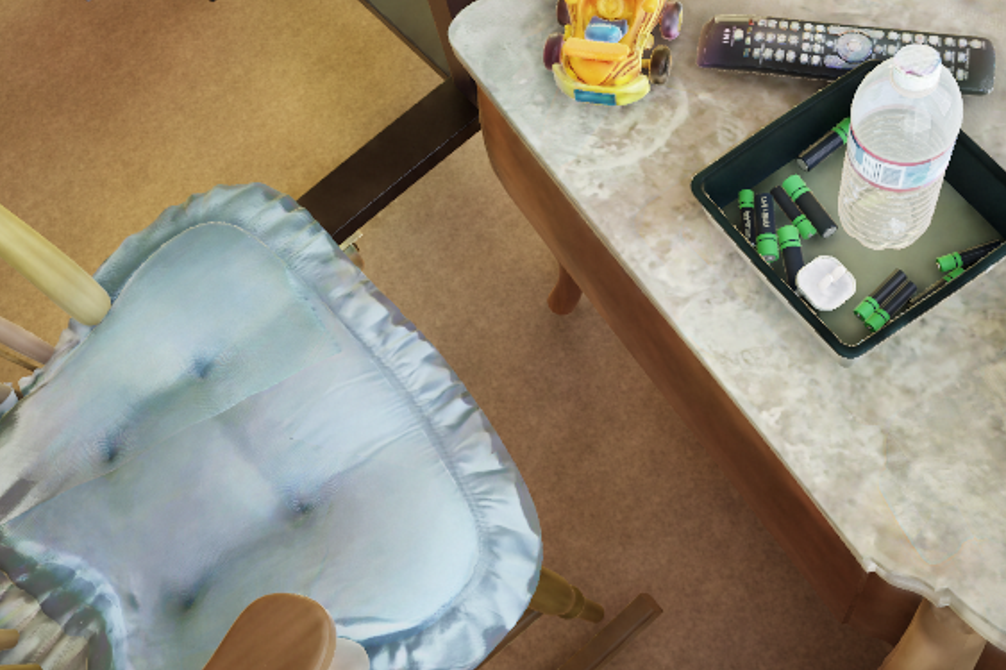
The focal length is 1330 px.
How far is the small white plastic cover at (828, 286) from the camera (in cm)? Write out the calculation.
Physical span ≈ 3.5 cm
Endpoints: (809, 264), (843, 303)
Span in pixels = √((843 - 809)² + (303 - 264)²) = 52 px
Distance = focal length · physical span / span in pixels = 1330 · 3.5 / 52 = 89.5 cm
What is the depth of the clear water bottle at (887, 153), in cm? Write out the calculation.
Physical span ≈ 6.1 cm
Endpoints: (847, 148), (948, 162)
Span in pixels = √((948 - 847)² + (162 - 148)²) = 102 px
Distance = focal length · physical span / span in pixels = 1330 · 6.1 / 102 = 79.5 cm
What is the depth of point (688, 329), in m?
0.938
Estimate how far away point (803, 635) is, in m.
1.368
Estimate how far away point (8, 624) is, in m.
1.067
